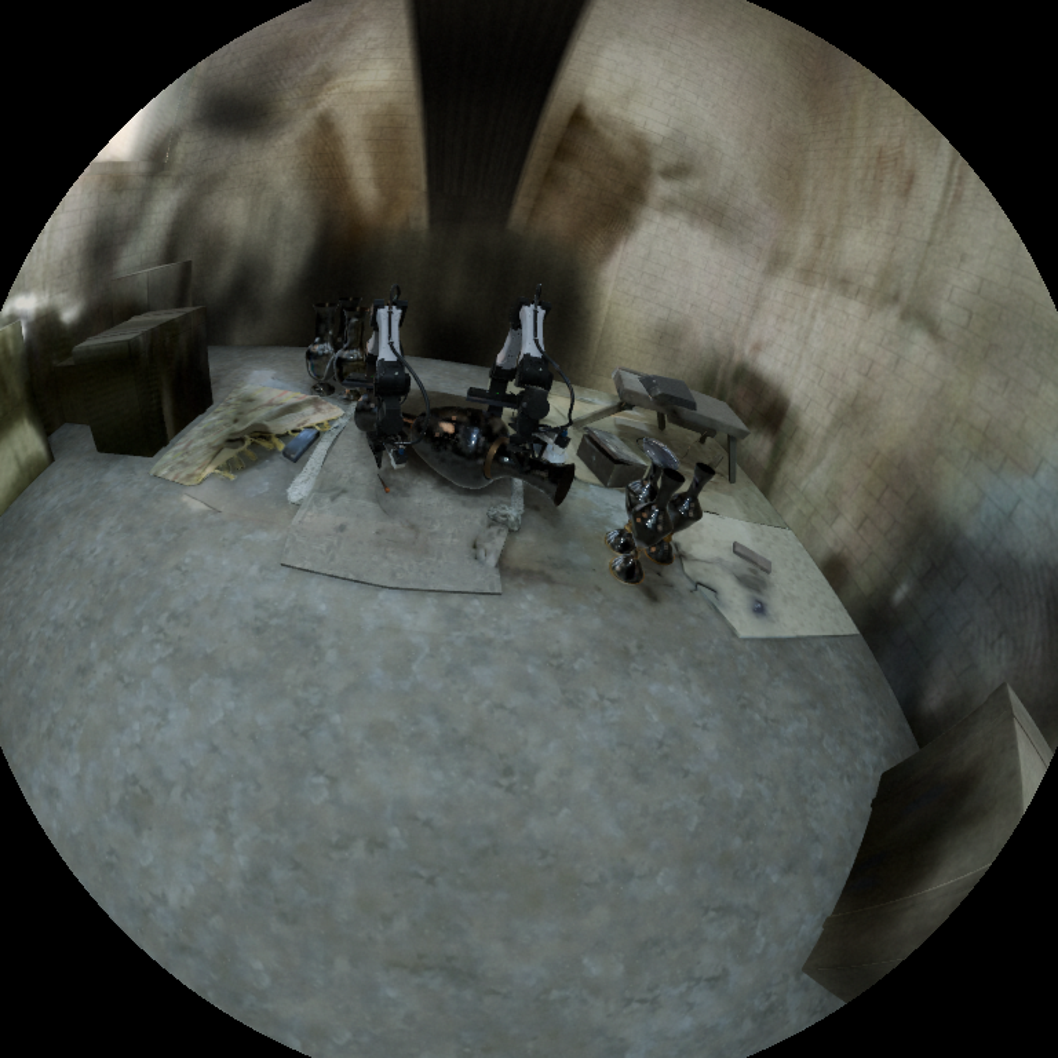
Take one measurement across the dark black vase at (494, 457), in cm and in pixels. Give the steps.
Real size ≈ 18.6 cm
Endpoints: (480, 487), (509, 429)
Size in the image = √((509 − 480)² + (487 − 429)²) = 65 px
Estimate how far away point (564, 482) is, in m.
1.083
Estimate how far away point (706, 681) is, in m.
0.813
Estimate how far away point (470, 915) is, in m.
0.372
